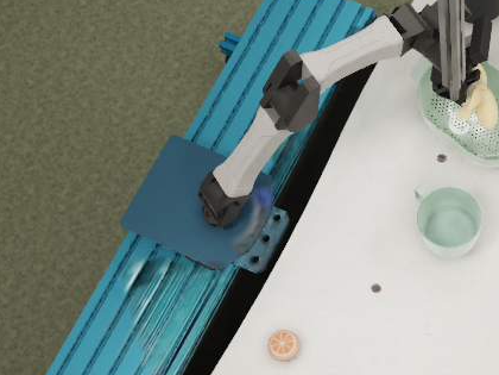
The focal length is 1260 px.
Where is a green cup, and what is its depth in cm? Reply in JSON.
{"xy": [458, 220], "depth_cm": 247.0}
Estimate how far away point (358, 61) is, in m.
2.201
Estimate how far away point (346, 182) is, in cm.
252.6
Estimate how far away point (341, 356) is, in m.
2.378
